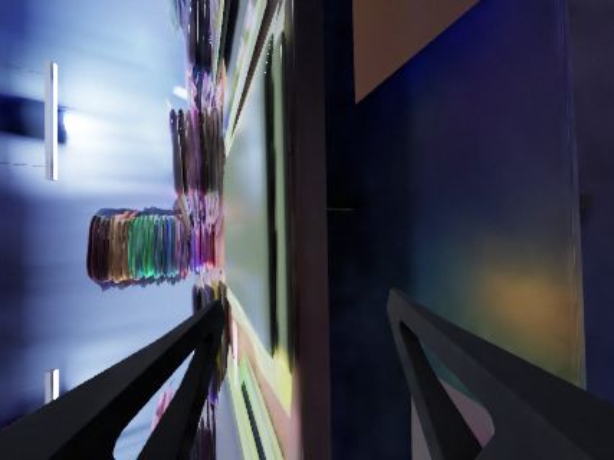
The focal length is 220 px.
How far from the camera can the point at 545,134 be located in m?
0.236

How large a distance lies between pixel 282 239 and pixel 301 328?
2.73 inches

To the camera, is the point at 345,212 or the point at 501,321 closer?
the point at 501,321

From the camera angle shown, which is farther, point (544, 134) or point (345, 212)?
point (345, 212)

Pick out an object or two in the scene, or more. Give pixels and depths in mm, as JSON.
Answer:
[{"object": "flat pack", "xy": [263, 311], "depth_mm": 179}]

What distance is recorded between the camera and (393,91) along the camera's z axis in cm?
42.5

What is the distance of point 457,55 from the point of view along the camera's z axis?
0.317 metres

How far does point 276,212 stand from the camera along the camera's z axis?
0.572 feet

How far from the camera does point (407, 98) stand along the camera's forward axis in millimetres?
396

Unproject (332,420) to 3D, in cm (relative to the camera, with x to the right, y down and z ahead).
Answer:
(7.5, 54.7, 63.6)

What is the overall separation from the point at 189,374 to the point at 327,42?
0.820 metres

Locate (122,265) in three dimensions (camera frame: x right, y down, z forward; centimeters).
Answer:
(-65.0, 12.6, 80.3)

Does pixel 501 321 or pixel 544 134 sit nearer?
pixel 544 134

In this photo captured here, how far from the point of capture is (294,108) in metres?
0.172

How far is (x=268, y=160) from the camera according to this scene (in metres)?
0.177

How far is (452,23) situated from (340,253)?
473 millimetres

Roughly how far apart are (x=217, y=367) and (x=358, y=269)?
0.398 metres

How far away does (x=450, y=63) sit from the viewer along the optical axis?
1.072ft
